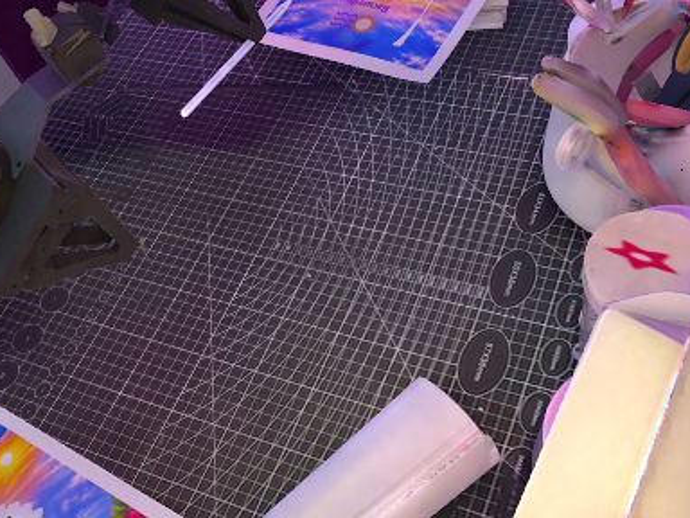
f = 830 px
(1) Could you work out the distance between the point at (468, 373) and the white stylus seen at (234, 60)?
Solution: 31.0 cm
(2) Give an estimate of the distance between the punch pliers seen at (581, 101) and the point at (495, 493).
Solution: 26.1 cm
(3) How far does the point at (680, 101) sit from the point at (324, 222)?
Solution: 29.9 cm
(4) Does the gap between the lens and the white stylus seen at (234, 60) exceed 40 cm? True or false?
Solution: true
